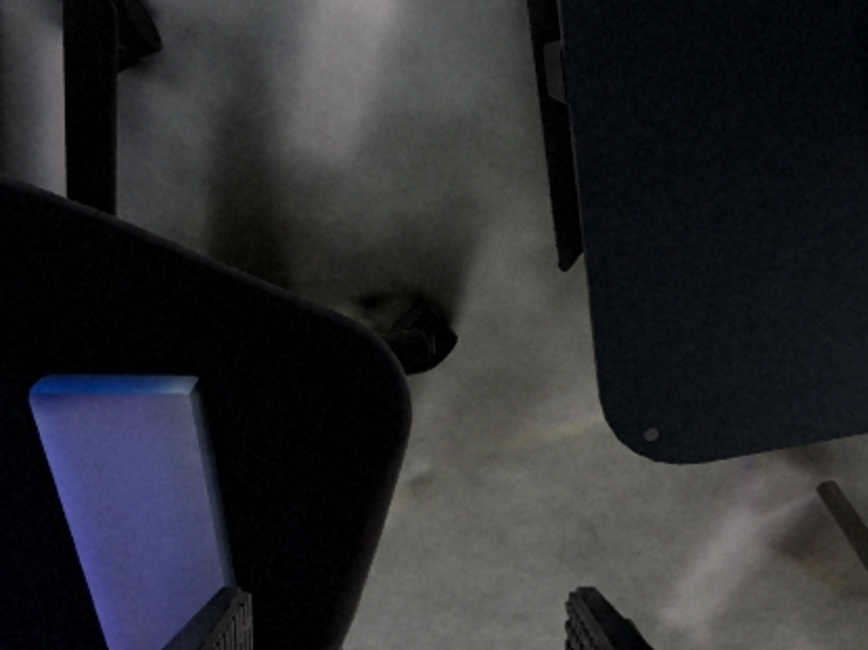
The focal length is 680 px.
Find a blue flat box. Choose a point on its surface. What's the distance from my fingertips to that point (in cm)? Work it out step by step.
Where the fingertips would meet: pixel (408, 615), depth ≈ 18.1 cm
Blue flat box: pixel (141, 529), depth ≈ 25.7 cm
Forward = object depth − fingertip depth = 25.7 − 18.1 = 7.6 cm
Right of the fingertips ≈ -10.2 cm
Down from the fingertips ≈ -1.1 cm
Distance = √(forward² + right² + down²) = √(7.6² + (-10.2)² + (-1.1)²) = 12.8 cm
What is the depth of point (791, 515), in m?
0.872
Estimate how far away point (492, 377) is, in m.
0.769
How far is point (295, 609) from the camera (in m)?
0.303
